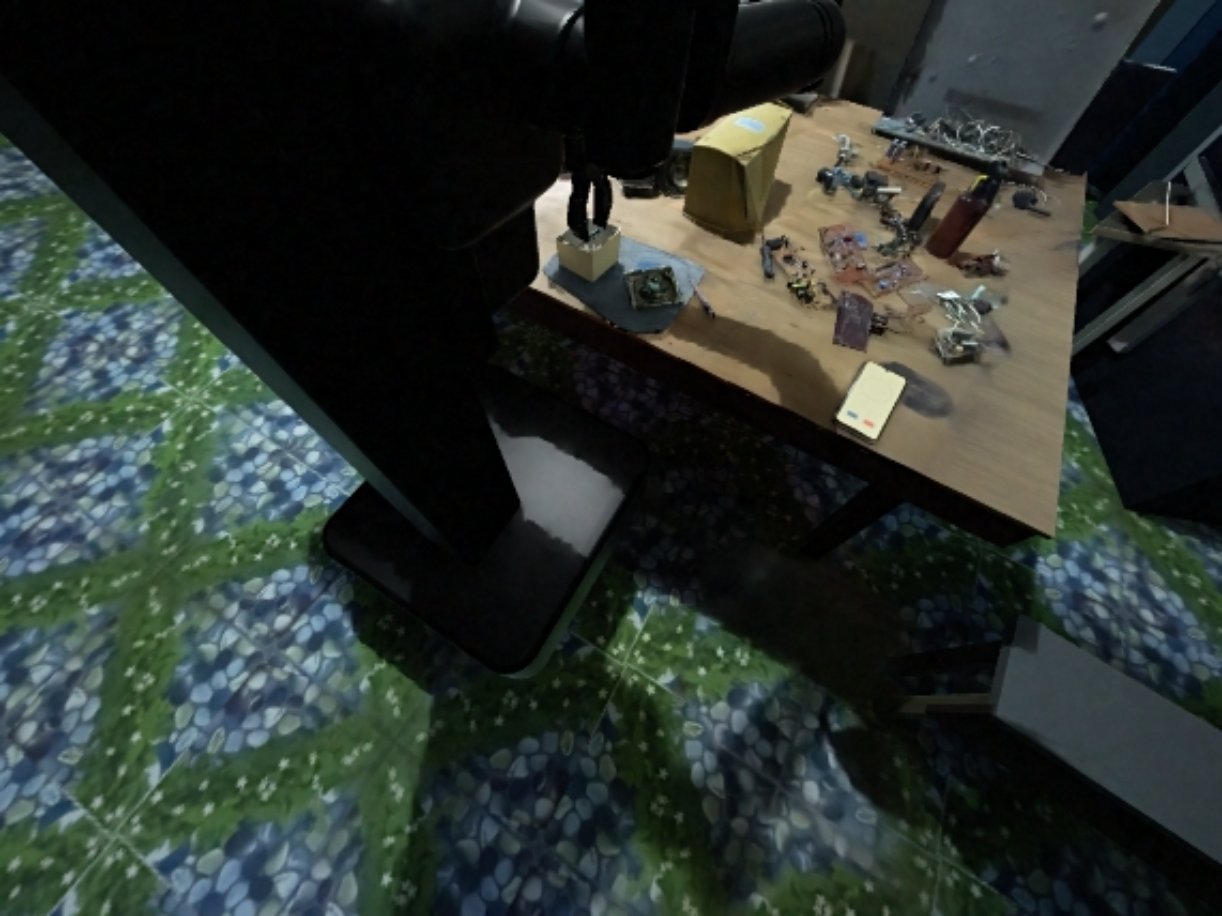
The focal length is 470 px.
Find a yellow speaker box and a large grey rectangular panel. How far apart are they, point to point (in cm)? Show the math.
Yellow speaker box: pixel (743, 140), depth: about 94.6 cm
Large grey rectangular panel: pixel (1036, 33), depth: about 106.3 cm
Difference across the image: about 75.4 cm
Depth difference = 106.3 - 94.6 = 11.7 cm
Total distance = sqrt(difference across the image^2 + depth difference^2) = sqrt(75.4^2 + 11.7^2) = 76.3 cm
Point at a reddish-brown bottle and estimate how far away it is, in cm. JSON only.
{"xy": [959, 227], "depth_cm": 95.8}
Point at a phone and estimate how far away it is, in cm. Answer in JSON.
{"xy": [861, 399], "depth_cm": 81.3}
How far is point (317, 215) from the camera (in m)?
0.381
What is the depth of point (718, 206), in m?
1.011
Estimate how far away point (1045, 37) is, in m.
1.060
